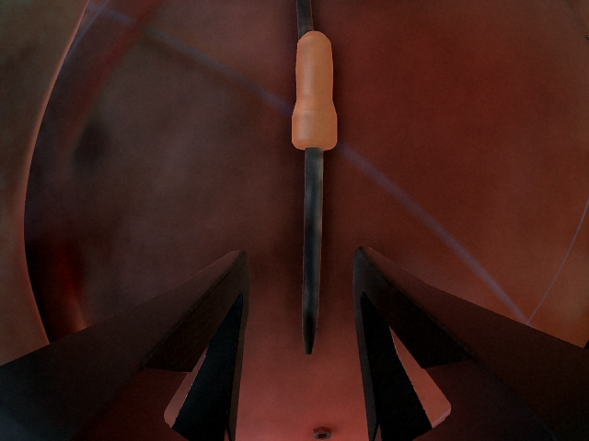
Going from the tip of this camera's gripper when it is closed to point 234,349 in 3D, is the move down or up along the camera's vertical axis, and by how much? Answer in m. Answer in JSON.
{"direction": "down", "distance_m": 0.021}

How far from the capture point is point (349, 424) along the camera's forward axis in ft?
0.380

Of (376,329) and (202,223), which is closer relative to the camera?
(376,329)

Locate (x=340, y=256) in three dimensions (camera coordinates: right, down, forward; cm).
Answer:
(1.7, 1.4, 9.8)

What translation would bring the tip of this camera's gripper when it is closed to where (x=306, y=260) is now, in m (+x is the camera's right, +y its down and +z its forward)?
(0.002, -0.001, 0.000)

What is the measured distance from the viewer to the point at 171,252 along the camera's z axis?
0.097 metres

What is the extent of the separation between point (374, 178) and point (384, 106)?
29 mm

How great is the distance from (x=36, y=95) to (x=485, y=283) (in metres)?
0.204

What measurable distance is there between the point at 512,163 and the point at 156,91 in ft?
0.532

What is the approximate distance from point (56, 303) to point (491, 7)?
297mm

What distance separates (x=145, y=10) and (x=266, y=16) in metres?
0.059

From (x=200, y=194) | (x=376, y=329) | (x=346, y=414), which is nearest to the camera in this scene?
(x=376, y=329)

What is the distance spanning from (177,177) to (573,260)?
24.2 cm

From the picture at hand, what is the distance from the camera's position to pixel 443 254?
0.324ft

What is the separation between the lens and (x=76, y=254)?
0.316ft

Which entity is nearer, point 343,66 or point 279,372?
point 343,66

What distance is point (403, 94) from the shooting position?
8.7cm

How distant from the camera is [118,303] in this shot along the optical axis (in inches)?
3.96

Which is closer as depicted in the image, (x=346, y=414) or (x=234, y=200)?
(x=234, y=200)

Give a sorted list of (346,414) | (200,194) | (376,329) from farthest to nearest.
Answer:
(346,414)
(200,194)
(376,329)

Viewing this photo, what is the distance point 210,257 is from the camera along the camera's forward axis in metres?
0.097

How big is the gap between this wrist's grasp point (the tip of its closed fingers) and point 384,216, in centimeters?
3.7

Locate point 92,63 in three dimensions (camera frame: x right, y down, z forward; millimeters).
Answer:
(-96, -75, 81)

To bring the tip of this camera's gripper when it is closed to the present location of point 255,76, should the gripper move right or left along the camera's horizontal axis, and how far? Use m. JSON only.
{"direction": "left", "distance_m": 0.017}

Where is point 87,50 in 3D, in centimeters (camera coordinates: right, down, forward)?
(-10.2, -8.4, 7.9)

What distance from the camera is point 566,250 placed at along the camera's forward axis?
10.1 centimetres

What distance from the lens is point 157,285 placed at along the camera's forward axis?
3.90 inches
